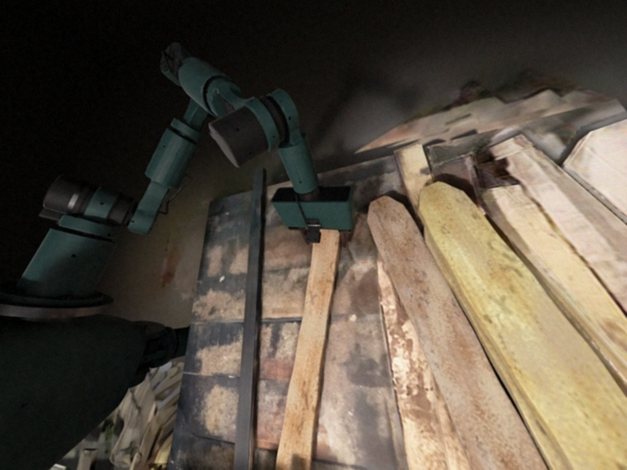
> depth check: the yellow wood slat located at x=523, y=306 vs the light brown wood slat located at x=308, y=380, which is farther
light brown wood slat
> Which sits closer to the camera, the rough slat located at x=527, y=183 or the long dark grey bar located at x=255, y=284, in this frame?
rough slat
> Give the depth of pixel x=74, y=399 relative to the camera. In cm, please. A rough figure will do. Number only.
37
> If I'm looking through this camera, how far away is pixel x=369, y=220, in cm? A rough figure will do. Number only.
44
